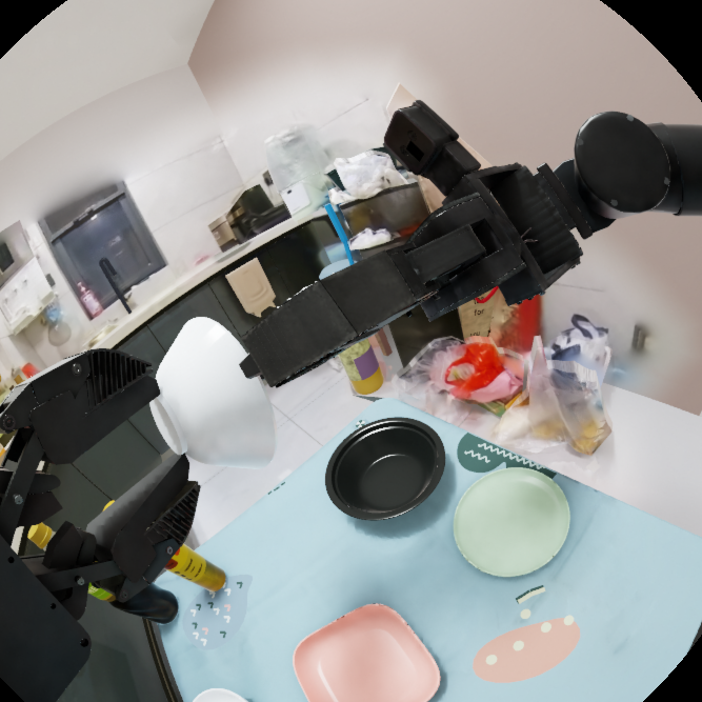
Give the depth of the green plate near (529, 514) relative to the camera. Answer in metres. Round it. 0.28
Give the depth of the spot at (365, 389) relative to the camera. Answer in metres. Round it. 1.29
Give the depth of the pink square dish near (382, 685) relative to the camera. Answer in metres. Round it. 0.18
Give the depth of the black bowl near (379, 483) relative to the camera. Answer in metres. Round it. 0.40
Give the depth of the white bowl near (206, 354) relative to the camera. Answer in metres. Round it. 0.16
